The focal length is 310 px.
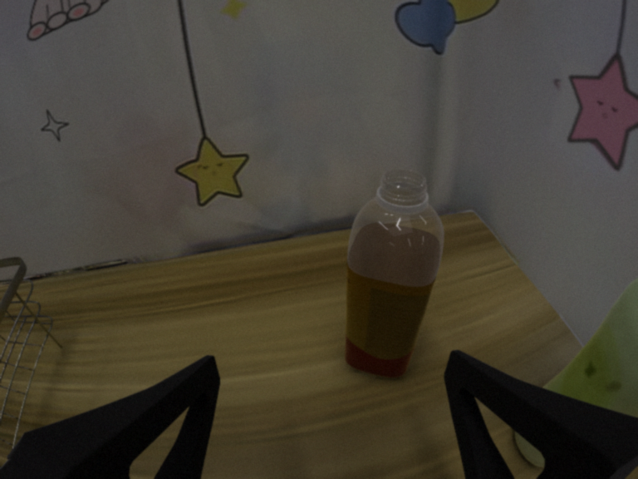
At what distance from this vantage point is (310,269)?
1.171 ft

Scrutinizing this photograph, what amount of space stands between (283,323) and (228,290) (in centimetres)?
8.2

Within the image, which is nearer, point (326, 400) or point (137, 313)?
point (326, 400)

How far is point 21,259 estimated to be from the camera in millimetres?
207

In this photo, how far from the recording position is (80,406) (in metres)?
0.207

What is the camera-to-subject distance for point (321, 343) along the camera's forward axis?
0.275 meters

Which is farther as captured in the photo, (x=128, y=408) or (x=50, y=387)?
(x=50, y=387)

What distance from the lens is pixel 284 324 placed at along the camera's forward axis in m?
0.295

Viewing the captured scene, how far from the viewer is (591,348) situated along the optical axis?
0.120 m

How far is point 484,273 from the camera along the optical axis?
1.085 ft

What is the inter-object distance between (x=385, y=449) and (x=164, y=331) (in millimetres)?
245

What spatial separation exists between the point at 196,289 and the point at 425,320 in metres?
0.257

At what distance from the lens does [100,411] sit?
0.169 ft

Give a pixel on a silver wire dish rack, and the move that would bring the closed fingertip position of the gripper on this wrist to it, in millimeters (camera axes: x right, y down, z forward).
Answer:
[5, 306], offset (-293, 13, 65)

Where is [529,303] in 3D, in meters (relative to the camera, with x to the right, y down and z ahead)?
(0.240, 0.072, 0.286)

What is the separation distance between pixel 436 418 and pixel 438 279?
0.537 ft

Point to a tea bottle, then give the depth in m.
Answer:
(382, 329), 0.198 m

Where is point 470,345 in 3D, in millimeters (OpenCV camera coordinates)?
(145, 102, 257)
